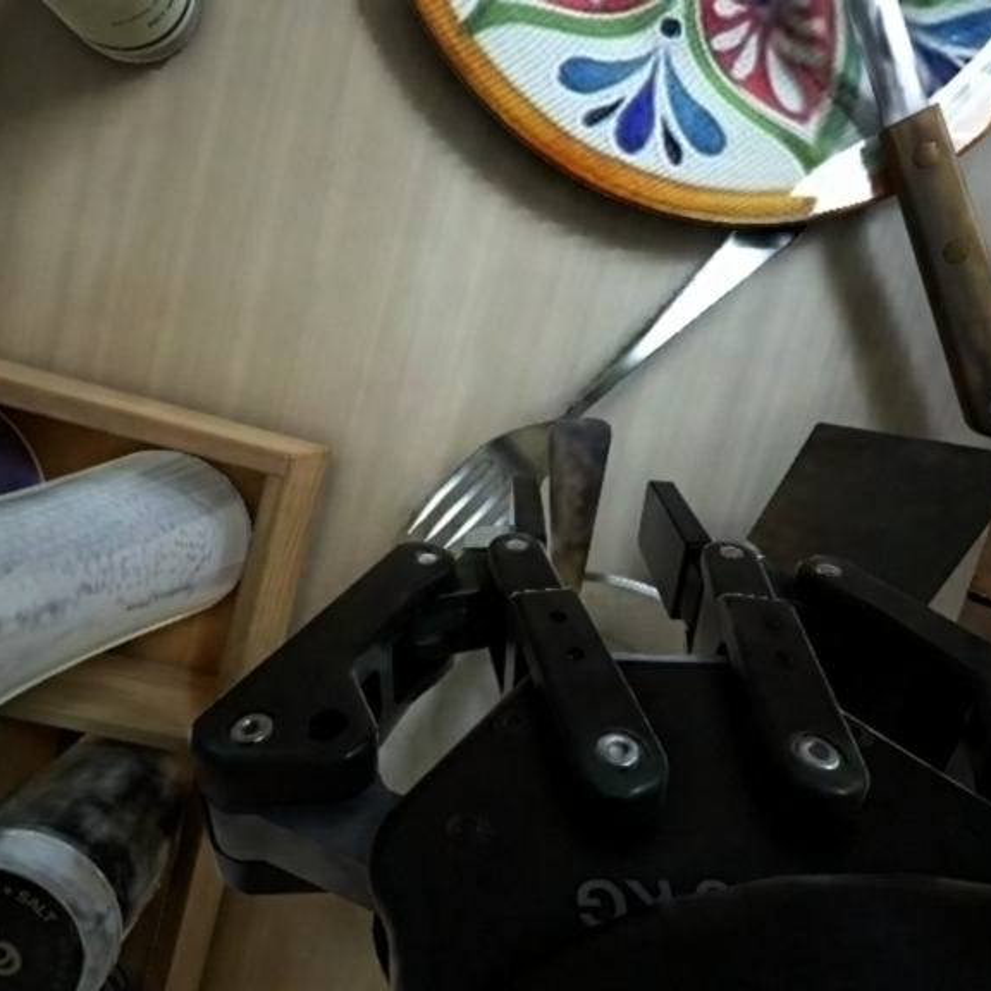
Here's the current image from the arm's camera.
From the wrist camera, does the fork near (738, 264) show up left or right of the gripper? right
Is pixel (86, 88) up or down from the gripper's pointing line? up
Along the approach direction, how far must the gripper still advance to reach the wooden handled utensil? ~7.2 cm
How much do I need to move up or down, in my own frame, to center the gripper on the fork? up by 5.8 cm
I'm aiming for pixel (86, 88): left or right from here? left
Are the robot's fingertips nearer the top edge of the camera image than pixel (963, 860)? yes
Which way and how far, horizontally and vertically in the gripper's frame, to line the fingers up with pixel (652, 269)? right by 3.5 cm, then up by 5.6 cm
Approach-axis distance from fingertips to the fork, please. ~8.7 cm
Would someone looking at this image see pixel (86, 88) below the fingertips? no
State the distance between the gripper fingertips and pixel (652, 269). ~11.2 cm
